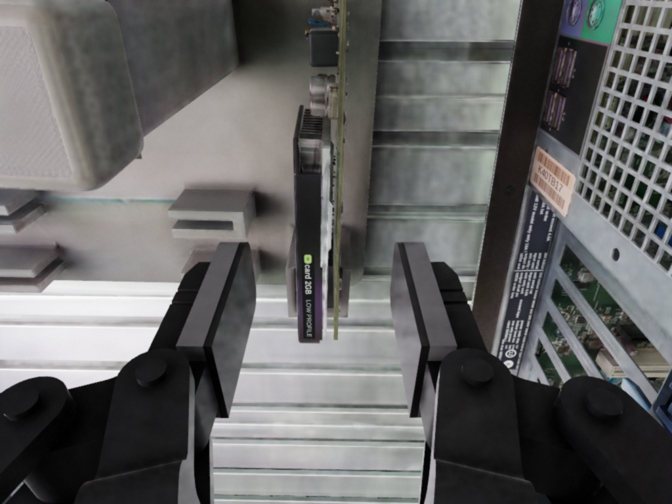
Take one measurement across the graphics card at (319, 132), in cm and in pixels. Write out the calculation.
Actual size: about 12.6 cm
Opposite edges: (313, 343), (323, 6)
Apparent size = sqrt((323 - 313)^2 + (343 - 6)^2) = 337 px
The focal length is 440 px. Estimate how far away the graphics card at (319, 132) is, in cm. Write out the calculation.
Distance = focal length * actual size / apparent size = 440 * 12.6 / 337 = 16.5 cm
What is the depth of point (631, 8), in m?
0.140
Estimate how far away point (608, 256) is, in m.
0.144
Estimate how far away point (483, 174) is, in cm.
22.6
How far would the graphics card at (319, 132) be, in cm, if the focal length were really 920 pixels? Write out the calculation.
Distance = focal length * actual size / apparent size = 920 * 12.6 / 337 = 34.4 cm
